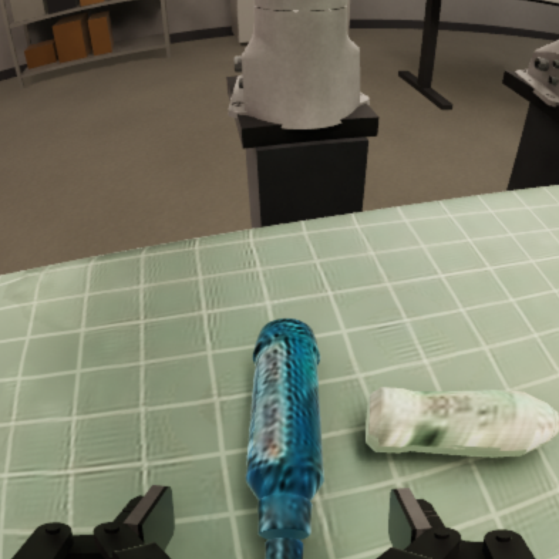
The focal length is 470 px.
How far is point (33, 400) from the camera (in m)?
0.29
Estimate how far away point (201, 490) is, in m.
0.25
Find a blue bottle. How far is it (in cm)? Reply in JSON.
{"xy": [278, 461], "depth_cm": 22.0}
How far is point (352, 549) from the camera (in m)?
0.23
